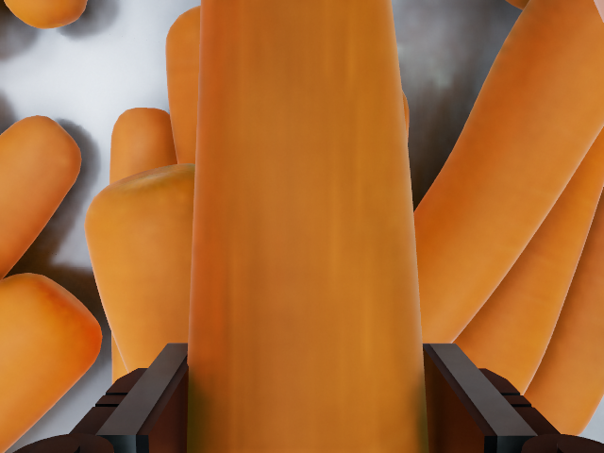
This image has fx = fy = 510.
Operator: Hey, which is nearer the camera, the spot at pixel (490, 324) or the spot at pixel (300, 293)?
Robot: The spot at pixel (300, 293)
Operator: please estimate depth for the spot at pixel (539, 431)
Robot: 0.07 m
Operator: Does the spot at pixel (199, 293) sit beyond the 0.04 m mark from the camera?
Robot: Yep
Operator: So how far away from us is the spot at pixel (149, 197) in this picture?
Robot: 0.13 m
